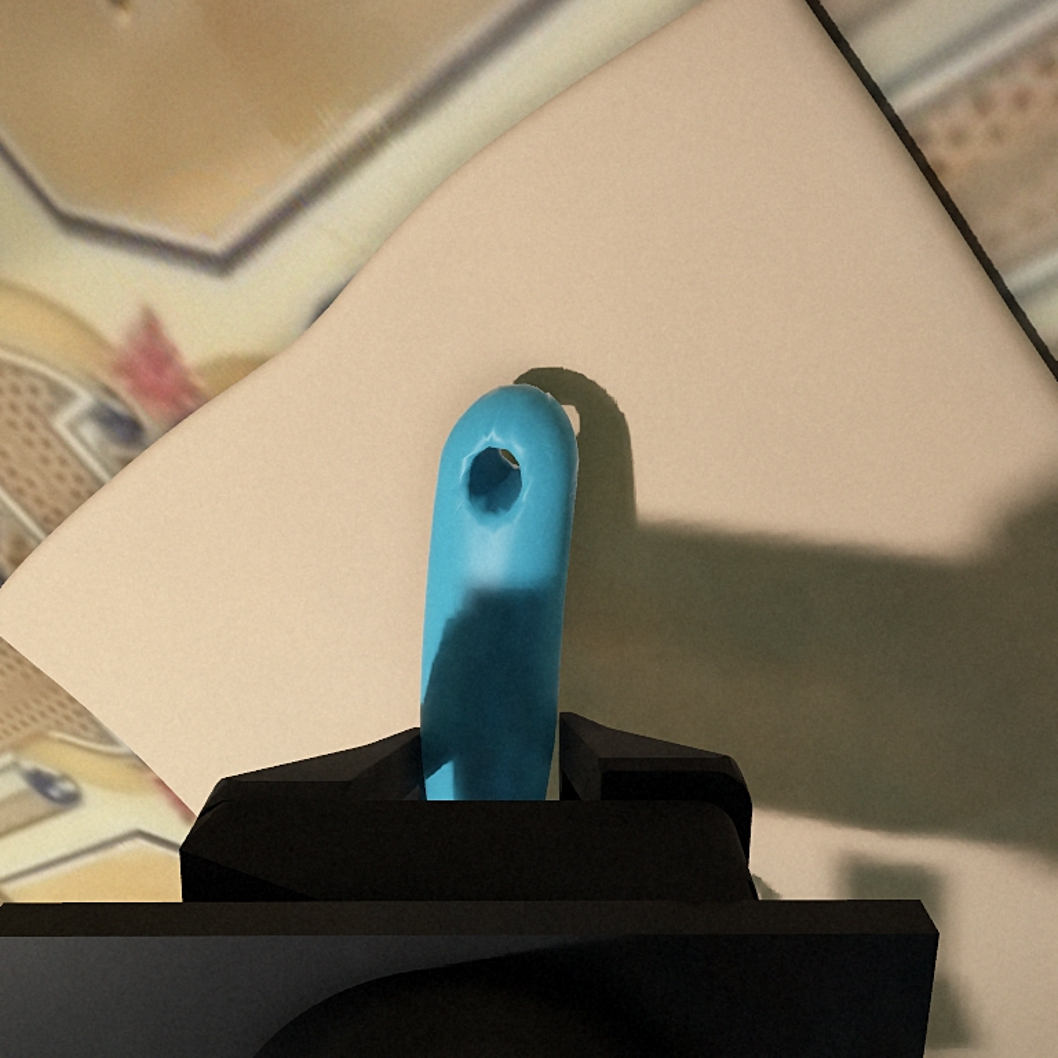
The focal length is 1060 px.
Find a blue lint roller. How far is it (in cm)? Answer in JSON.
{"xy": [500, 613], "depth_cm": 18.6}
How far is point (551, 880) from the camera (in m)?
0.12
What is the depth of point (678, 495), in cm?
20.5
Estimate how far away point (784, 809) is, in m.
0.24
